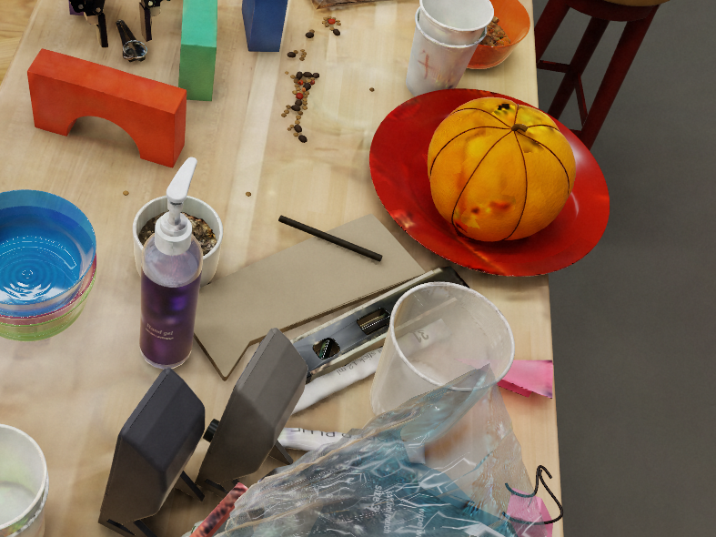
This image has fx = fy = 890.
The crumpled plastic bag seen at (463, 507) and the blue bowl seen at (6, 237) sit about 46.5cm from each other.
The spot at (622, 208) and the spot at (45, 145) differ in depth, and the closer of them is the spot at (45, 145).
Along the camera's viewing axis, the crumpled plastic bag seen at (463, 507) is 55.2cm out.
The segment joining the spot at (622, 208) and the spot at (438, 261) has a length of 166.3cm.
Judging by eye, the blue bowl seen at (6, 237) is 76.2cm from the camera.
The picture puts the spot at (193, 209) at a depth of 81.8cm.
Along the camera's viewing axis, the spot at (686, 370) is 215.9cm out.
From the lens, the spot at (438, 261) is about 89.5cm away.
